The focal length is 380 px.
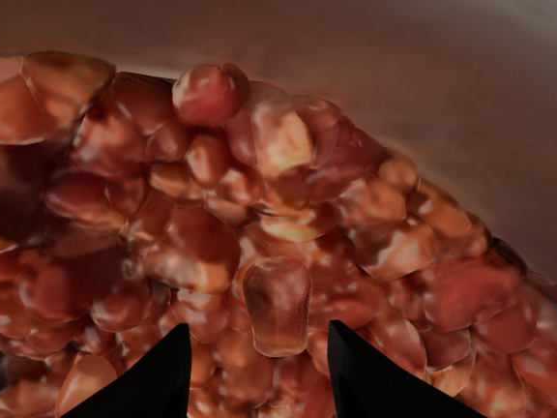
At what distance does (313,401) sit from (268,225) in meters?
0.070

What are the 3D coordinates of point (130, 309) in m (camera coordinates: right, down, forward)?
(-0.056, 0.038, 0.136)

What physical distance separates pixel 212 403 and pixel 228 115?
0.347ft

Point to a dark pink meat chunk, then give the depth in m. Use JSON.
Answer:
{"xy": [287, 318], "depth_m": 0.120}

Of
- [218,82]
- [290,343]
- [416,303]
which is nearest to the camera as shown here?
[218,82]

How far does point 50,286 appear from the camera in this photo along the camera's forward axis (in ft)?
0.405

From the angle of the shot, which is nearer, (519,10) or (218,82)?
(519,10)

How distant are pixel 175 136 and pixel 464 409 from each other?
10.4 centimetres

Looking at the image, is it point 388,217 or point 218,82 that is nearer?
point 218,82

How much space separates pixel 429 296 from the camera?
14.2cm

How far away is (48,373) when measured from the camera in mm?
146

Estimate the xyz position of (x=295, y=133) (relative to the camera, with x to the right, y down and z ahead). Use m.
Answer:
(0.005, -0.024, 0.118)

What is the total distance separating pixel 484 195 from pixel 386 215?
3.3cm

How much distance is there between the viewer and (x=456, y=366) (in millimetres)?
151

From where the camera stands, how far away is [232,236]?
140 millimetres

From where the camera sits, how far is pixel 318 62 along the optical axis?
81 mm

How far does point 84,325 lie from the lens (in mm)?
142

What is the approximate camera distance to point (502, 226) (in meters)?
0.147
